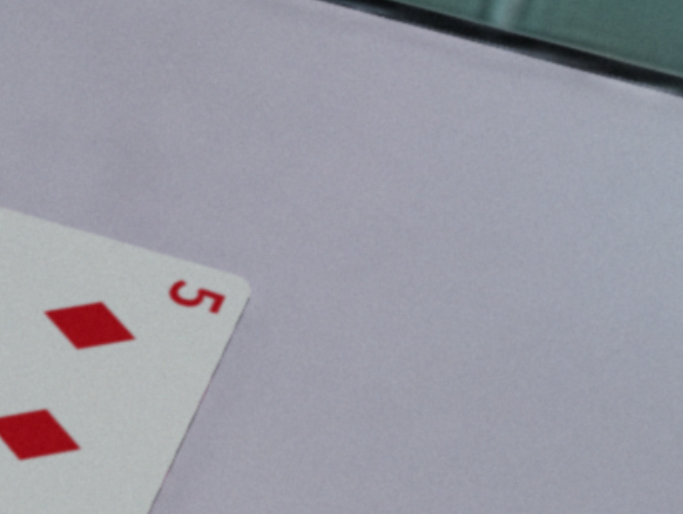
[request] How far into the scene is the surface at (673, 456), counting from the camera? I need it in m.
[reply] 0.399 m
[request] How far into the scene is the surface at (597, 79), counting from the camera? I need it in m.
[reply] 0.454 m
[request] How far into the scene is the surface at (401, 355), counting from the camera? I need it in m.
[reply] 0.408 m
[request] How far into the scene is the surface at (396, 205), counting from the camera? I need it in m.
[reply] 0.429 m
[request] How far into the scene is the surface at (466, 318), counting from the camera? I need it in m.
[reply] 0.414 m
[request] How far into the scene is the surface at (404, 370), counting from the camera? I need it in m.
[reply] 0.406 m
